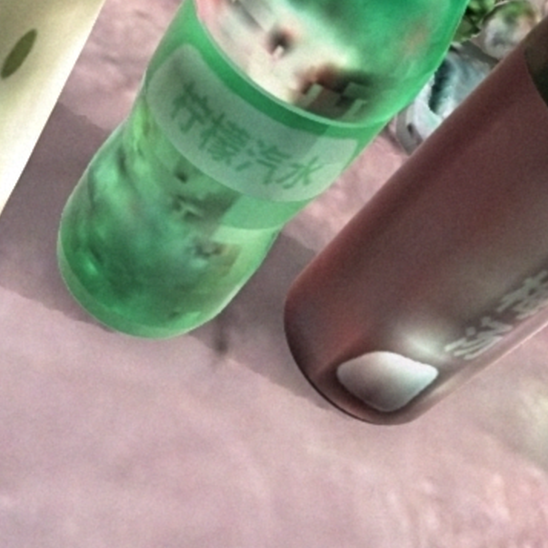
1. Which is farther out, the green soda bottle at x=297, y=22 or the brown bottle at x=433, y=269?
the brown bottle
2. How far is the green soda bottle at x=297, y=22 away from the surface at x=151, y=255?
87 mm
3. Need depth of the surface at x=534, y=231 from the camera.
248 mm
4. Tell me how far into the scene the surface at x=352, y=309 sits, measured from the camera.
294 mm
